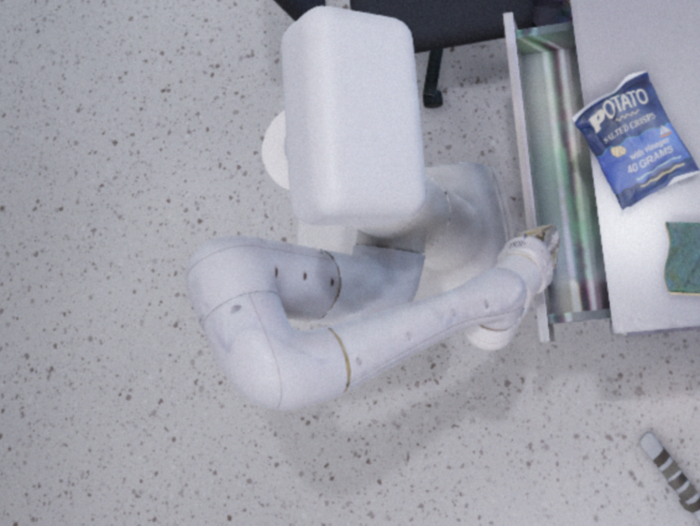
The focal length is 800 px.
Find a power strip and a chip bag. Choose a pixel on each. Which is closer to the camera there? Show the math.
Power strip: pixel (648, 438), depth ≈ 198.2 cm
Chip bag: pixel (628, 124), depth ≈ 126.6 cm
Compare the depths: 126.6 < 198.2
Answer: chip bag
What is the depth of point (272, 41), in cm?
242.8
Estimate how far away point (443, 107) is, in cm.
228.4
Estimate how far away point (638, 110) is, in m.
1.265
